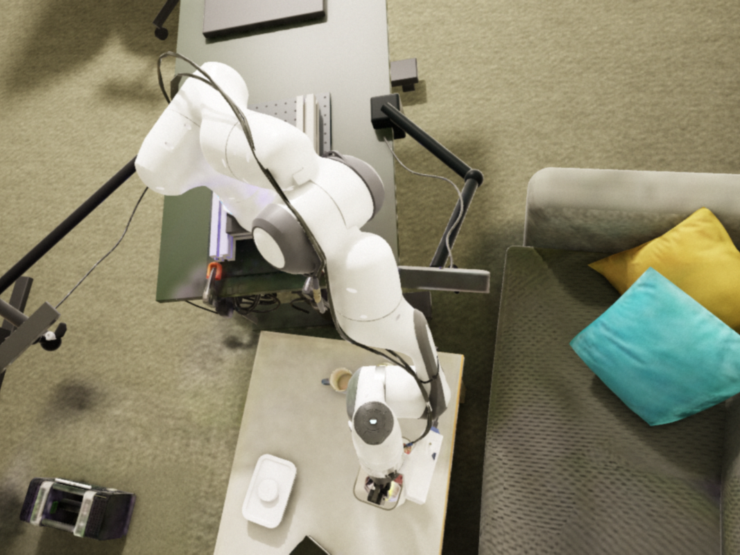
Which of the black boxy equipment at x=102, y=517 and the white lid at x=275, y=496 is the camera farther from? The black boxy equipment
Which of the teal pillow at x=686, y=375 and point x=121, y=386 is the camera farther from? Point x=121, y=386
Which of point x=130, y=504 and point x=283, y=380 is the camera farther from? Point x=130, y=504
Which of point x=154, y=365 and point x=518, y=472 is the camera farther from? Point x=154, y=365
